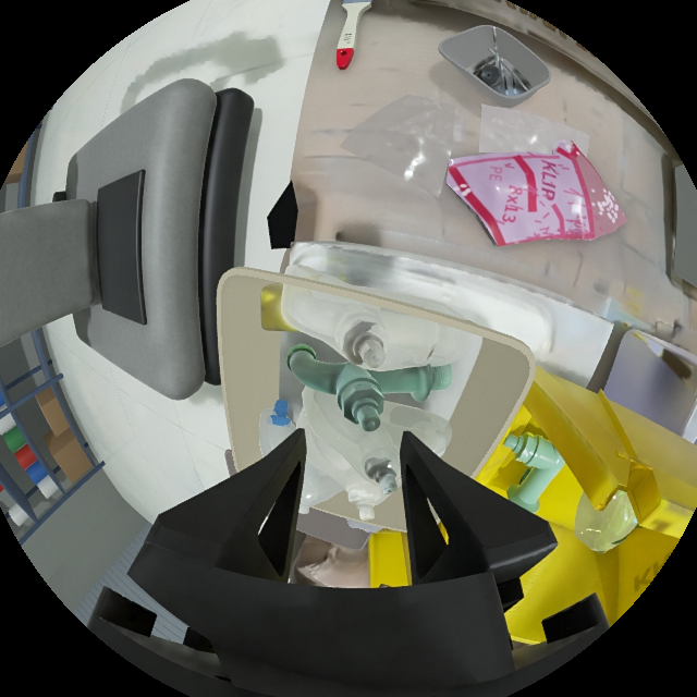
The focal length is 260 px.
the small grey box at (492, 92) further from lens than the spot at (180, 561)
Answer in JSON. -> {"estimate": true}
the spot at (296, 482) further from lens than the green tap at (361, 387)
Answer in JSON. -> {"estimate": false}
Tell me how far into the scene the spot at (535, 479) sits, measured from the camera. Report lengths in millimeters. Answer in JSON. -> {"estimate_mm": 143}
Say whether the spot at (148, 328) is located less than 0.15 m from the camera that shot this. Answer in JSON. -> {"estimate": false}
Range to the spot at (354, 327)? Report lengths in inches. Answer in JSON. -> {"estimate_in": 4.3}
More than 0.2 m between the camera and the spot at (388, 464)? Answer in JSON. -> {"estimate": false}
